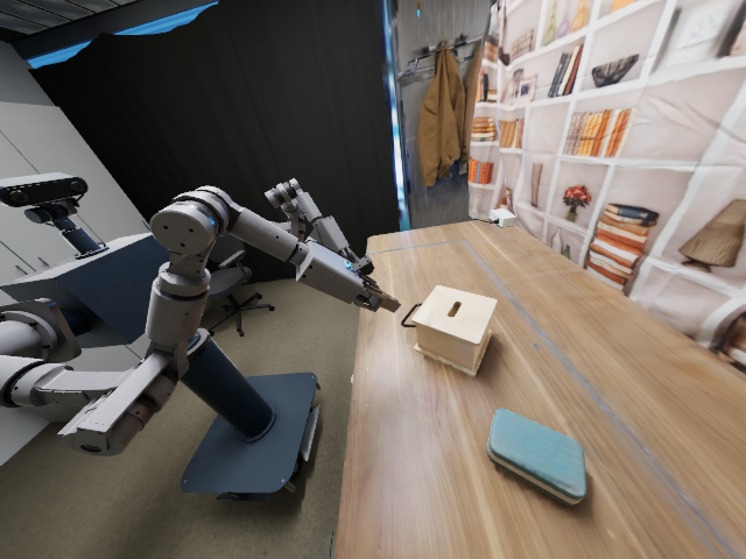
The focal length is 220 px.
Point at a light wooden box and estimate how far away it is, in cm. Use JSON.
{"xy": [465, 341], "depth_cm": 43.9}
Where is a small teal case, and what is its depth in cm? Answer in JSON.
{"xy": [527, 445], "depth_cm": 33.4}
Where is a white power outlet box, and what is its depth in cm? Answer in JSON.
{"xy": [508, 220], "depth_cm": 103.5}
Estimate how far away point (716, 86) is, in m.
0.392
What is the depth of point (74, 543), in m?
1.043
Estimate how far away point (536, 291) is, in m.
0.665
